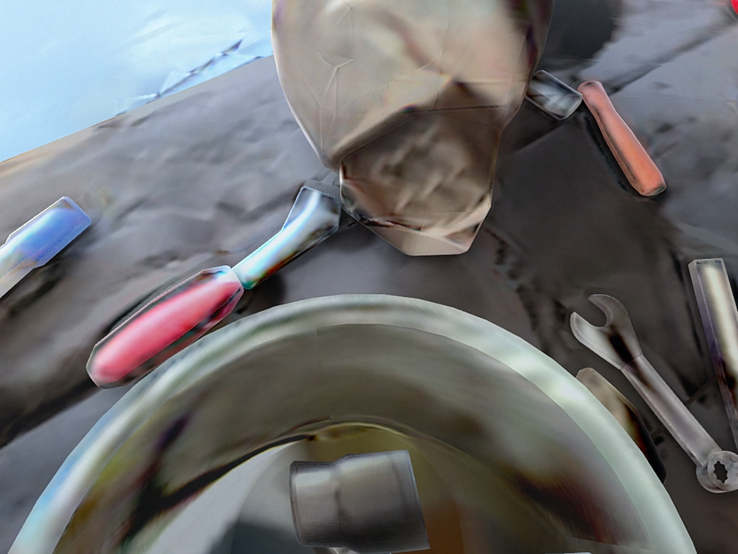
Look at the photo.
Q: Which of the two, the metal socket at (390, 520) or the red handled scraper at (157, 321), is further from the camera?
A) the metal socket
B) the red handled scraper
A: B)
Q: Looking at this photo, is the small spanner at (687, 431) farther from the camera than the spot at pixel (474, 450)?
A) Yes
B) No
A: A)
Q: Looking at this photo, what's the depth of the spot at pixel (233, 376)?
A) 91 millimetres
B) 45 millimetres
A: A)
